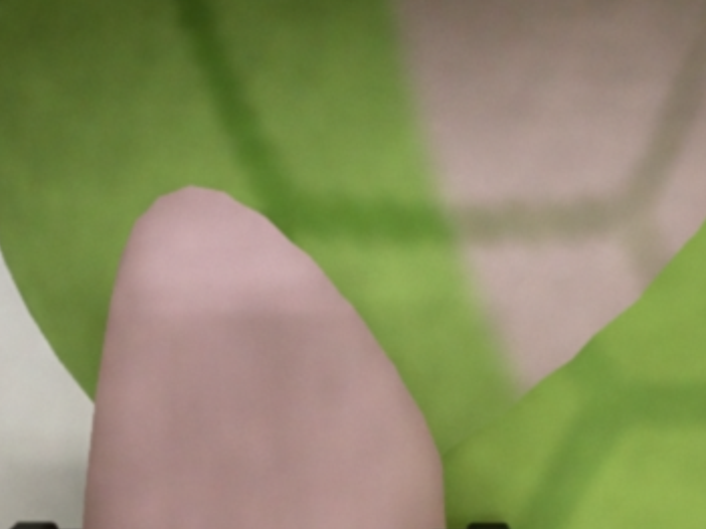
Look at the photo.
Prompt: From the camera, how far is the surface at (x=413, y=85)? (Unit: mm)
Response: 138 millimetres

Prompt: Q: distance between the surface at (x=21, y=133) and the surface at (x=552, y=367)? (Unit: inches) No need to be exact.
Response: 3 inches

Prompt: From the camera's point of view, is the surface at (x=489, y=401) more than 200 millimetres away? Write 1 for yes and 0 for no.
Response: 0

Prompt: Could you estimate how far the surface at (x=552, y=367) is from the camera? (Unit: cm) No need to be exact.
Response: 14 centimetres

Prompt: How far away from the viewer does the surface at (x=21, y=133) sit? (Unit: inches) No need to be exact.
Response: 6 inches

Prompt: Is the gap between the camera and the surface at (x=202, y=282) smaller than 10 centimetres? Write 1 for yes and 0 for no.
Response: 0

